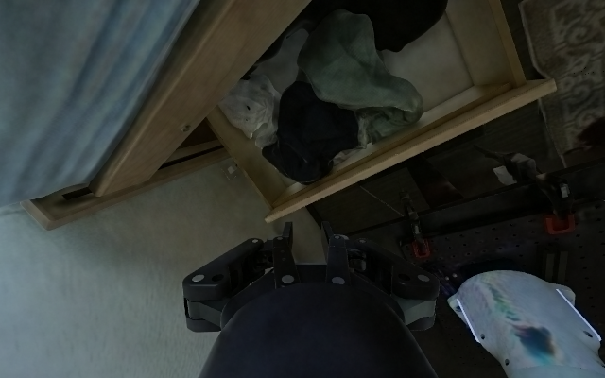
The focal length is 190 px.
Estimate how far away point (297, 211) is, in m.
1.157
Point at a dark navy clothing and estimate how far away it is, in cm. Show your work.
Location: (302, 153)
Endpoints: (284, 175), (330, 102)
Size in the image = √((330 - 284)² + (175 - 102)²) = 86 px
Actual size ≈ 21.5 cm
Distance from the camera = focal length × actual size / size in the image = 190 × 21.5 / 86 = 47.5 cm
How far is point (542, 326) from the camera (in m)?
0.279
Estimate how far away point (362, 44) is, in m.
0.360
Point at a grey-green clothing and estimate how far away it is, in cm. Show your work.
Location: (337, 77)
Endpoints: (320, 22), (382, 139)
Size in the image = √((382 - 320)² + (139 - 22)²) = 132 px
Actual size ≈ 28.7 cm
Distance from the camera = focal length × actual size / size in the image = 190 × 28.7 / 132 = 41.3 cm
